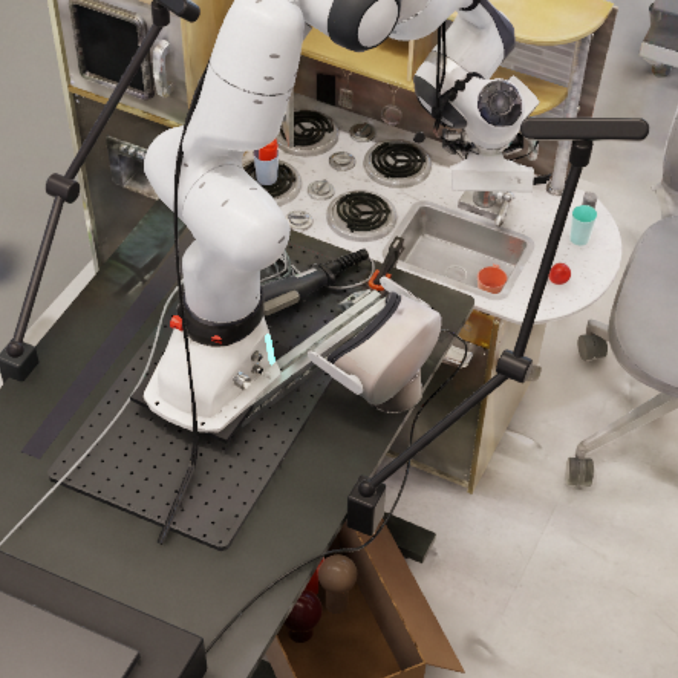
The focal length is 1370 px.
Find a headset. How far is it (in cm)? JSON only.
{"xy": [400, 349], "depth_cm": 203.6}
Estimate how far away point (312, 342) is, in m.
2.177
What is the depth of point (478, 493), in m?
2.936
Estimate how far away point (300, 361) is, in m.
2.151
